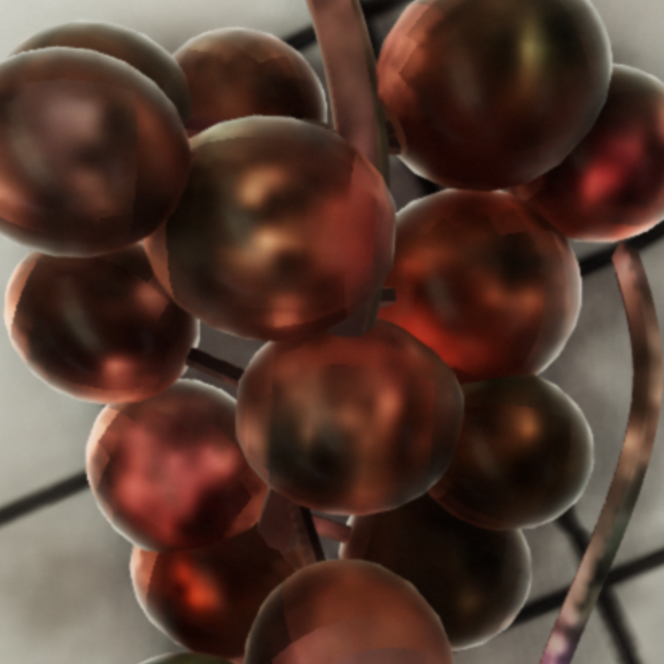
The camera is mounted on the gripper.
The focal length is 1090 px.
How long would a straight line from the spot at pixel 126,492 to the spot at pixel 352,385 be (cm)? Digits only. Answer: 3.0
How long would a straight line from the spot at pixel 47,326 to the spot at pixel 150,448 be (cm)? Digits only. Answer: 1.8
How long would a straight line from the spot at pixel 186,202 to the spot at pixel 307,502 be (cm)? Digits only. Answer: 3.2
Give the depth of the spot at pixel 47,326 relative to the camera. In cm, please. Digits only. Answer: 10.7
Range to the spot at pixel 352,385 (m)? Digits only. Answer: 0.103
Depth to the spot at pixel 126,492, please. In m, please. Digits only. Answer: 0.117
